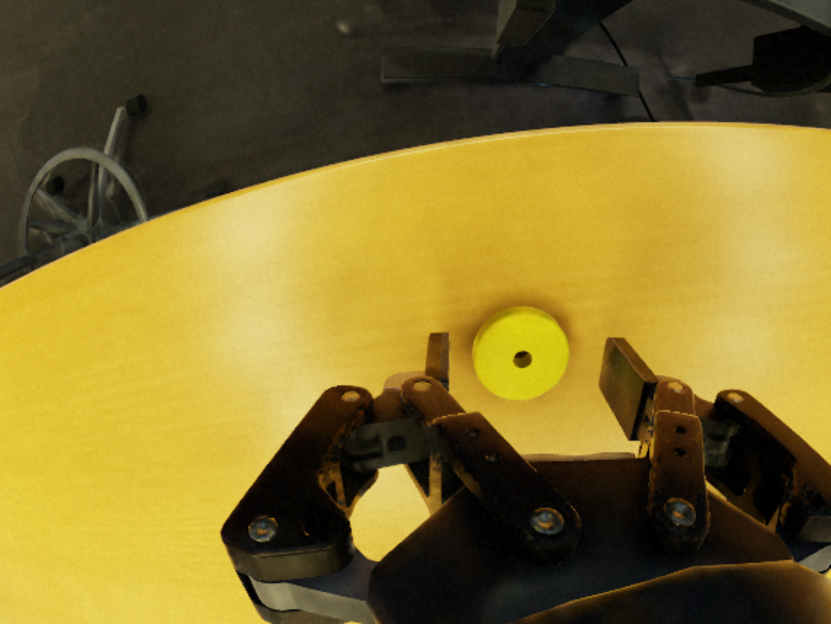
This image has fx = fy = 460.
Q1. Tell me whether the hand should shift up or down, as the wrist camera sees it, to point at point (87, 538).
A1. down

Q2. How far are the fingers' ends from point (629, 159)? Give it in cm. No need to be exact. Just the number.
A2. 8

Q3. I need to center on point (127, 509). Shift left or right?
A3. left

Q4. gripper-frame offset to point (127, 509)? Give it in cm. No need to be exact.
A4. 23 left; 11 down; 1 forward

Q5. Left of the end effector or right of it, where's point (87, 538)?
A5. left

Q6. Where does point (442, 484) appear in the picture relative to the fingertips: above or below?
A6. below

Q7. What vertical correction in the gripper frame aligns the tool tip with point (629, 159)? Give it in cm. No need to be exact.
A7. 7 up

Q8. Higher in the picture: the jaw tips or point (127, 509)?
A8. the jaw tips

